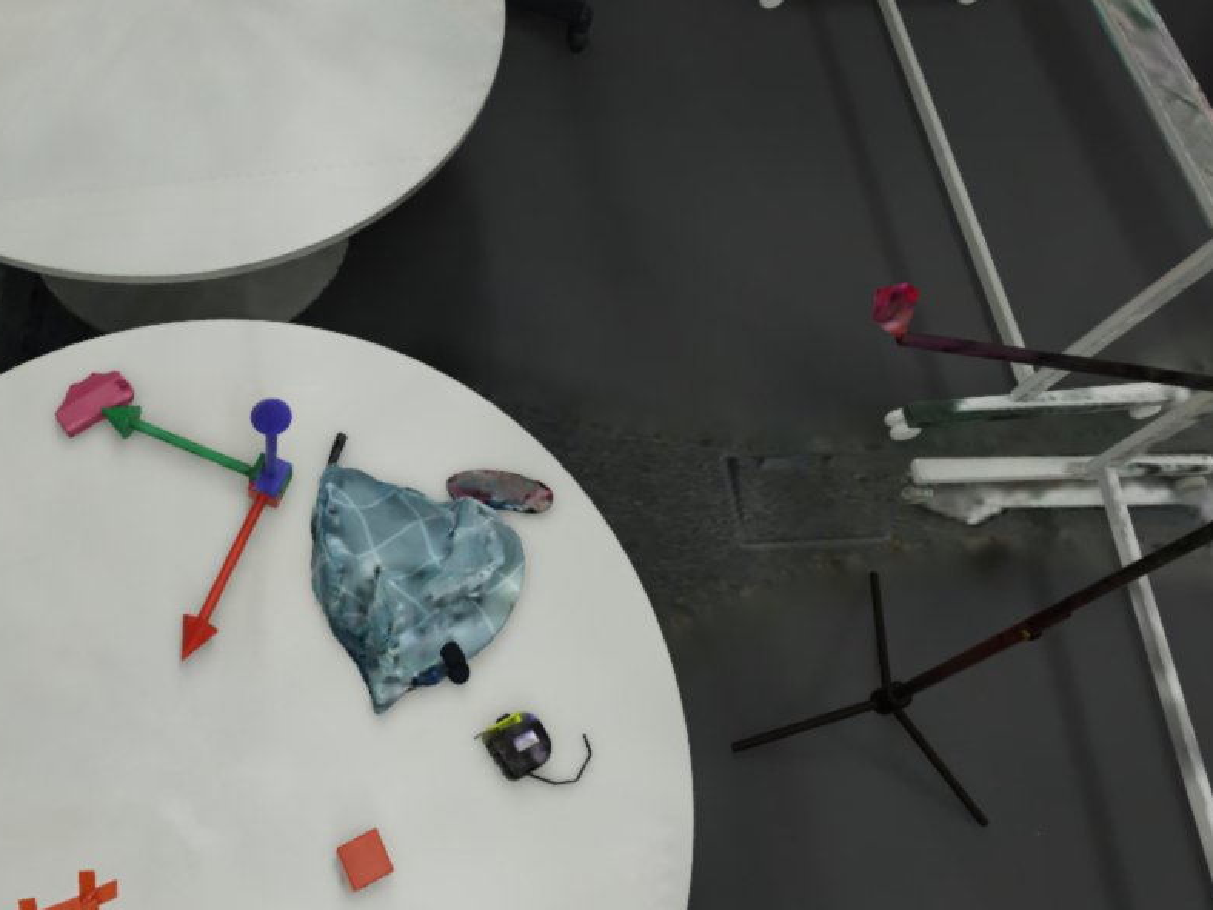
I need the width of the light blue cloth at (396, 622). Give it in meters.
0.26
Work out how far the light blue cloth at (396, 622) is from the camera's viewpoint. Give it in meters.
1.47
